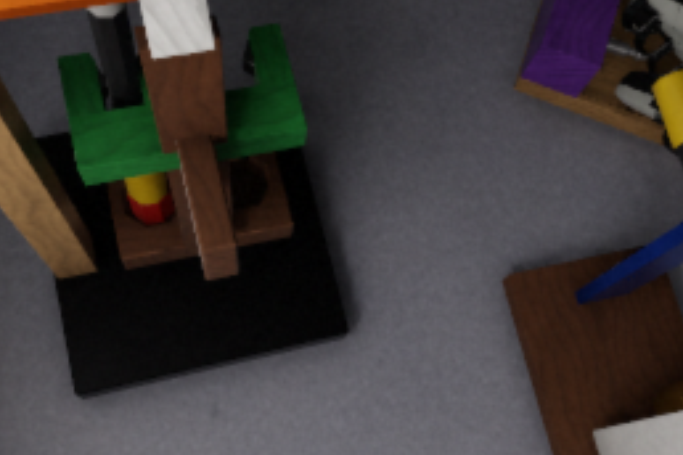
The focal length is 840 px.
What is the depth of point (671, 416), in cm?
33.8
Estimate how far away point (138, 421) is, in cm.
39.9
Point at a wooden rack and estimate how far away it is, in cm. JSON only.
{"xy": [191, 104], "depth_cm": 25.5}
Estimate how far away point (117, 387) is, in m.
0.389
